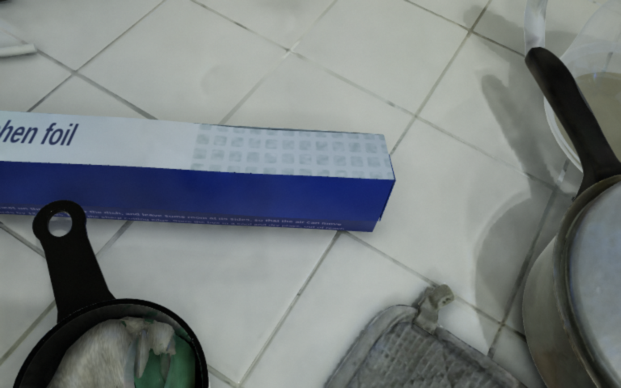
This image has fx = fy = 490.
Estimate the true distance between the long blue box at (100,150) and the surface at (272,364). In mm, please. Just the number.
148

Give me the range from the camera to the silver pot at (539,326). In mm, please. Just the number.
270

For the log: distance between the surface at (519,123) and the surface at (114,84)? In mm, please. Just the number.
301

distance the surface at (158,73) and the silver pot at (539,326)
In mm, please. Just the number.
301

